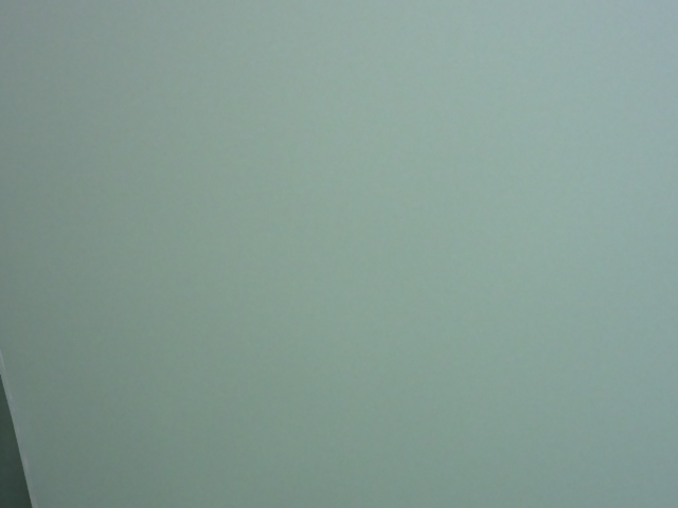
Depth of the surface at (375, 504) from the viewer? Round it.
45 cm
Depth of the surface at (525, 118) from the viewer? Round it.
29 cm
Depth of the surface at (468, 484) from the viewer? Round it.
40 cm
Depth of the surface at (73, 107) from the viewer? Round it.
40 cm
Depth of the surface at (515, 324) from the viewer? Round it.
34 cm
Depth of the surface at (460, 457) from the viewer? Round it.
39 cm
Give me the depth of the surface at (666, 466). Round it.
33 cm
